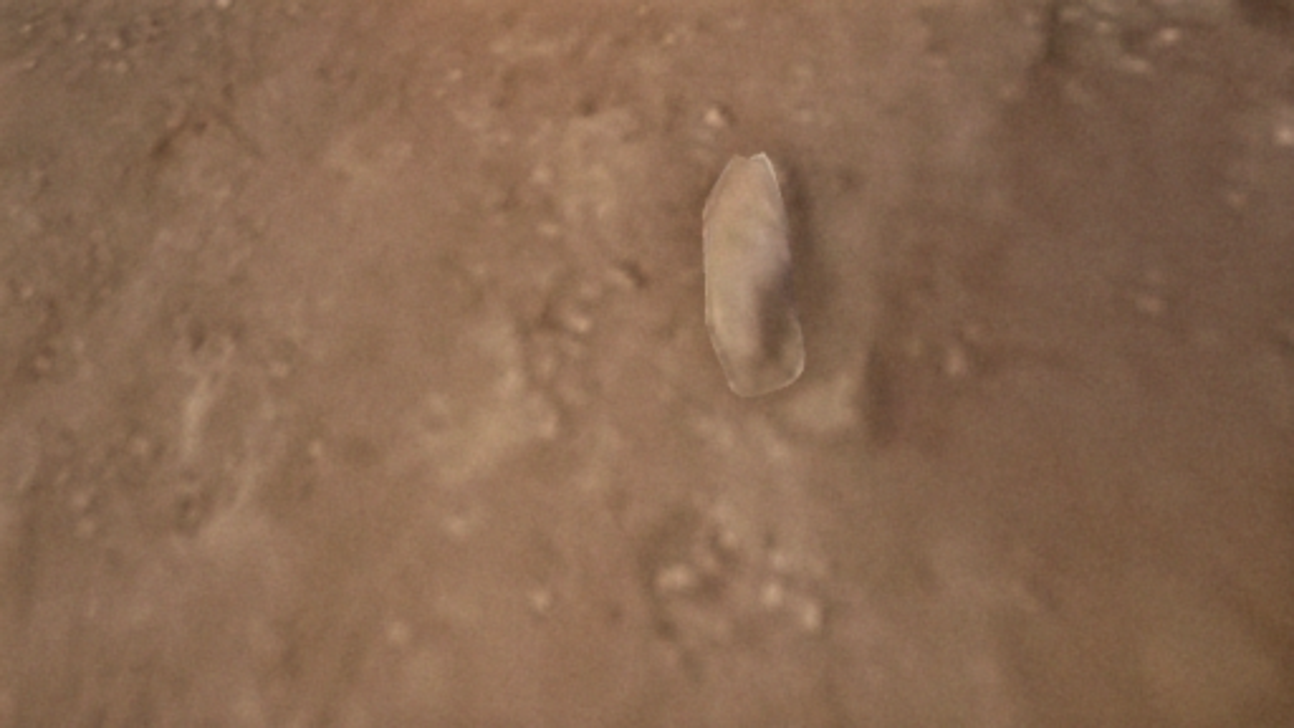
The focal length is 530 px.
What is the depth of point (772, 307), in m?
0.075
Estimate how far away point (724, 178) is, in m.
0.079
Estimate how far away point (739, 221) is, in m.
0.076
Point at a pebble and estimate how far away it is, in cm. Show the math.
Location: (736, 261)
Endpoints: (732, 159), (762, 393)
Size in pixels = sqrt((762 - 732)^2 + (393 - 159)^2) = 236 px
Real size ≈ 3.5 cm
Depth = focal length * real size / size in pixels = 530 * 3.5 / 236 = 7.9 cm
